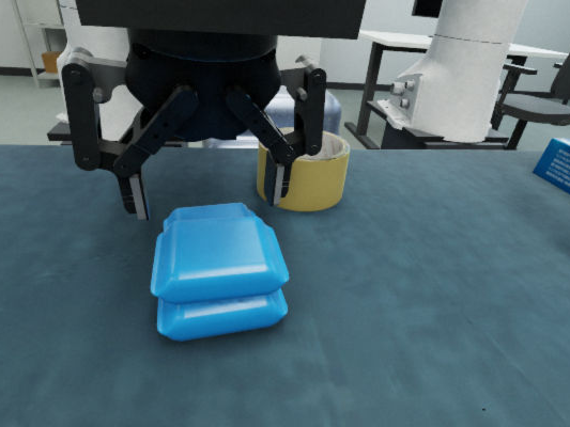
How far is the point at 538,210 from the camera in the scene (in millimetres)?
367

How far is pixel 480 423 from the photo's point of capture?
17.1cm

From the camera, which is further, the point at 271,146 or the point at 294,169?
the point at 294,169

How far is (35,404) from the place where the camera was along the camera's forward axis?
0.167 meters

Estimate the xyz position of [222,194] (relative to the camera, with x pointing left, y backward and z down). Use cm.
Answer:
(6.2, -34.7, -1.9)

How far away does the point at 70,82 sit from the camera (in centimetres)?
16.8

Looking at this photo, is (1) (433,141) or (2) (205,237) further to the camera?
(1) (433,141)

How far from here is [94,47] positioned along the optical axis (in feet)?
1.293

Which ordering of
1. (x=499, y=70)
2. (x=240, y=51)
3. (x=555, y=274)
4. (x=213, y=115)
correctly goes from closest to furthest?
(x=240, y=51), (x=213, y=115), (x=555, y=274), (x=499, y=70)

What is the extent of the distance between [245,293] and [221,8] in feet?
0.446

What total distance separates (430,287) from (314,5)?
0.209m

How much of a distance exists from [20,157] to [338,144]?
0.343 meters

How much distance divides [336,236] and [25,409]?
225 millimetres

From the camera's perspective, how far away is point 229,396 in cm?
17.5

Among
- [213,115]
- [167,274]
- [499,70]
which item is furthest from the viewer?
[499,70]

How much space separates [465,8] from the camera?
46.7 centimetres

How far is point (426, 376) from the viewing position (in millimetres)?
192

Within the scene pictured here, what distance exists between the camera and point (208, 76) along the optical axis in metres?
0.186

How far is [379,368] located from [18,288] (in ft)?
0.751

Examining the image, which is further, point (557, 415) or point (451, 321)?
point (451, 321)

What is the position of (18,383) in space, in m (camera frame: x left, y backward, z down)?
(0.131, -0.175, 0.084)

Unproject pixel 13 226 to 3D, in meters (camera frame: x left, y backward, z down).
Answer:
(0.215, -0.280, 0.011)

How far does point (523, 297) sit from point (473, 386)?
0.102 m
